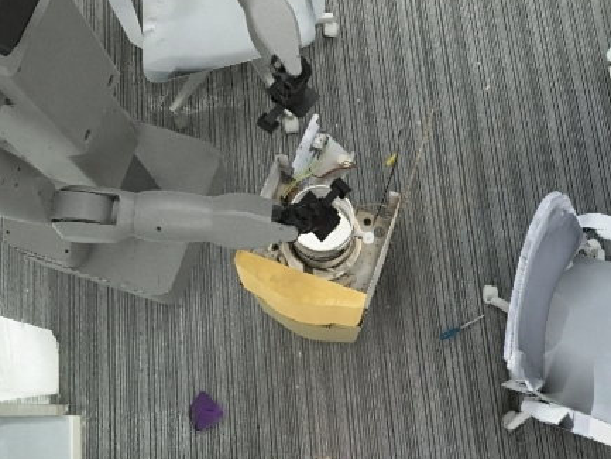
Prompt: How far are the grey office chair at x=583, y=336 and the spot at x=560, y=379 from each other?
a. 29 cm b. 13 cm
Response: b. 13 cm

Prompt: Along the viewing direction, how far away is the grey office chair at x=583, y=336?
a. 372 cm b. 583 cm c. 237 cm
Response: c. 237 cm

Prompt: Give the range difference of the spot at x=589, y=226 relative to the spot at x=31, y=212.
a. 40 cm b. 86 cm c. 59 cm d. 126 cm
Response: c. 59 cm

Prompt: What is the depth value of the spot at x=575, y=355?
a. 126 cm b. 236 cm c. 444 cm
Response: b. 236 cm

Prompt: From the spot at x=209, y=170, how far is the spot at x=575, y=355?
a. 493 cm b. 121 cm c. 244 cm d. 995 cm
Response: b. 121 cm

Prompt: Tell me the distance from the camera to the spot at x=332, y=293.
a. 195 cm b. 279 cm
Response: a. 195 cm

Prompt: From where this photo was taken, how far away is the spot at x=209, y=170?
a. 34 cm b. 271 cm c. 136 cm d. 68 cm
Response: b. 271 cm

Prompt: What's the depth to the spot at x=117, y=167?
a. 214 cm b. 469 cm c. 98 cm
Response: a. 214 cm

